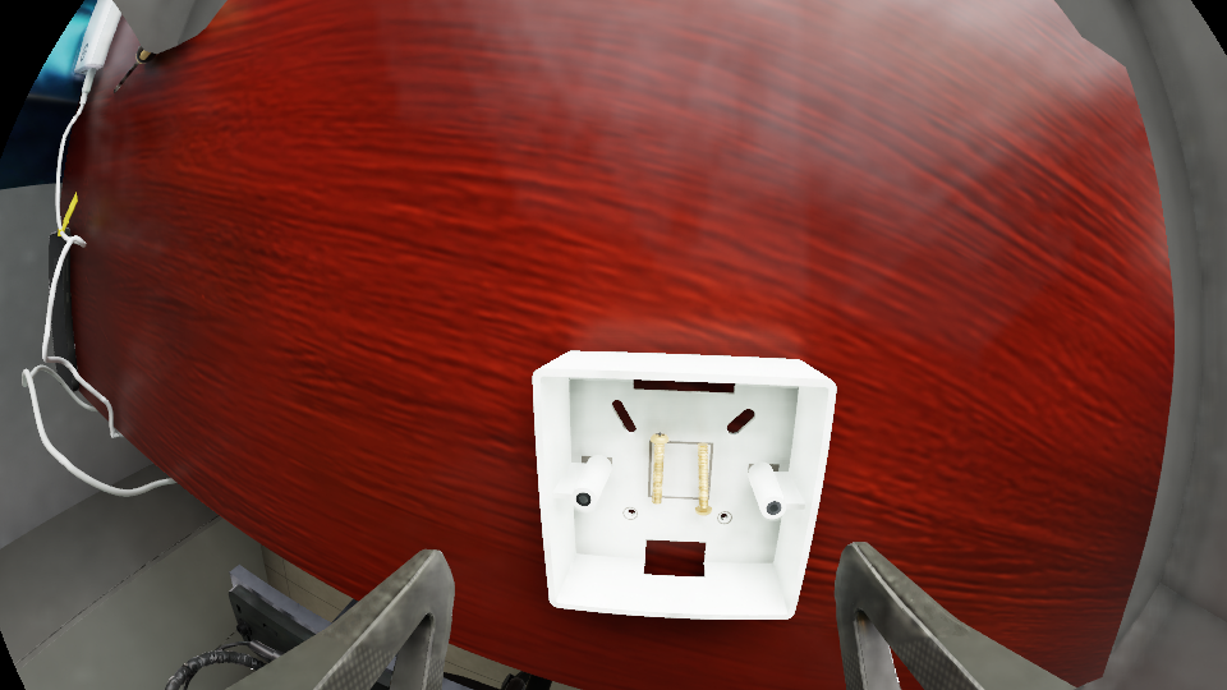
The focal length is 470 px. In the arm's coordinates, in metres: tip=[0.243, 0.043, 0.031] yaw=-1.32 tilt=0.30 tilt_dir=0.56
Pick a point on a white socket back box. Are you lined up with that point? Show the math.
White socket back box: pixel (782, 475)
Where the gripper would land: (660, 454)
Offset right in the picture ≈ 0.045 m
Offset up in the picture ≈ -0.009 m
Picture right, in the arm's axes = (cos(yaw), sin(yaw)) = (cos(-1.32), sin(-1.32)) = (0.248, -0.969)
Picture up, in the arm's axes = (-sin(yaw), cos(yaw)) = (0.969, 0.248)
Move = offset right · picture right + offset up · picture up = 0.045 · (0.248, -0.969) + (-0.009) · (0.969, 0.248) = (0.002, -0.046) m
Target = tip + move = (0.243, 0.043) + (0.002, -0.046) = (0.245, -0.003) m
Length of the move = √(0.002² + (-0.046)²) = 0.046 m
Lined up (within 0.02 m)? 0.046 ≥ 0.02, so no
